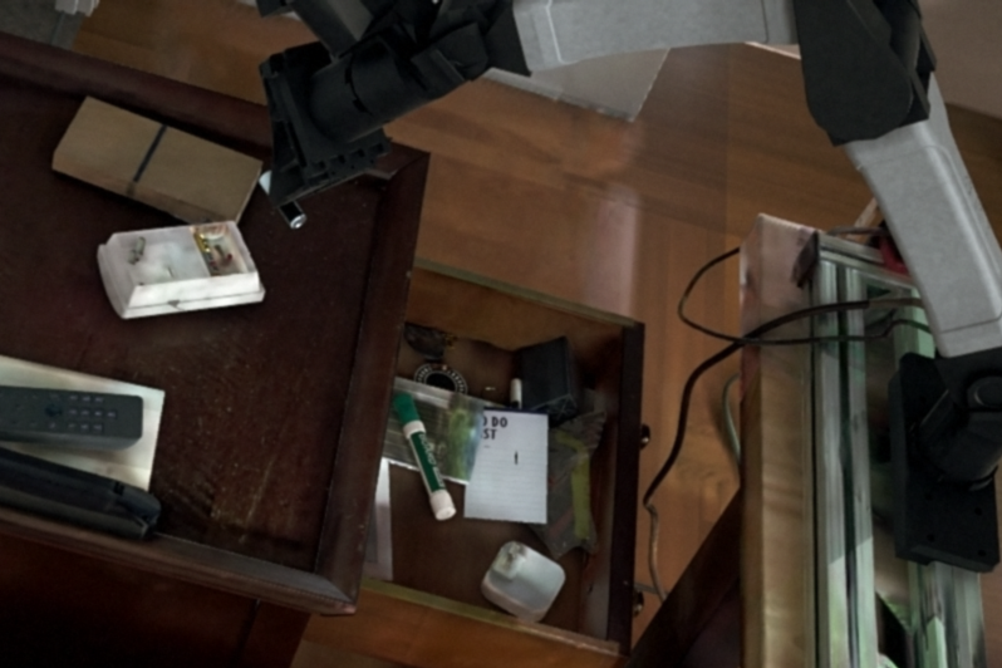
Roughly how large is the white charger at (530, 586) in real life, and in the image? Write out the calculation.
Actual span ≈ 5.8 cm
Opposite edges: (492, 564), (553, 599)
Apparent span = √((553 − 492)² + (599 − 564)²) = 70 px
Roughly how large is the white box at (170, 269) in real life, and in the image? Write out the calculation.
Actual span ≈ 12.0 cm
Opposite edges: (103, 278), (252, 259)
Apparent span = √((252 − 103)² + (278 − 259)²) = 150 px
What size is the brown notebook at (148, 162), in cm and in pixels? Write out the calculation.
Actual span ≈ 16.3 cm
Opposite edges: (66, 131), (247, 200)
Apparent span = √((247 − 66)² + (200 − 131)²) = 194 px
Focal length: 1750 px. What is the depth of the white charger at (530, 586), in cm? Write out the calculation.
Depth = focal length × actual span ÷ apparent span = 1750 × 5.8 ÷ 70 = 145.0 cm
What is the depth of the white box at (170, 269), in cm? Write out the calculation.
Depth = focal length × actual span ÷ apparent span = 1750 × 12.0 ÷ 150 = 140.0 cm
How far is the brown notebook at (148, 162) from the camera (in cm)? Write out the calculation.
Depth = focal length × actual span ÷ apparent span = 1750 × 16.3 ÷ 194 = 147.0 cm
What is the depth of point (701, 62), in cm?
291.6
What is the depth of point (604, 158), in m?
2.710
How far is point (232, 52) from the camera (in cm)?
265.9
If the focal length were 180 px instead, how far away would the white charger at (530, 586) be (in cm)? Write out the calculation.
Depth = focal length × actual span ÷ apparent span = 180 × 5.8 ÷ 70 = 14.9 cm
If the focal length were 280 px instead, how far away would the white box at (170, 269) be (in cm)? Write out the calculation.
Depth = focal length × actual span ÷ apparent span = 280 × 12.0 ÷ 150 = 22.4 cm
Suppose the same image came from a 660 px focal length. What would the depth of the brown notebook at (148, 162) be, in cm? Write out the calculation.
Depth = focal length × actual span ÷ apparent span = 660 × 16.3 ÷ 194 = 55.5 cm
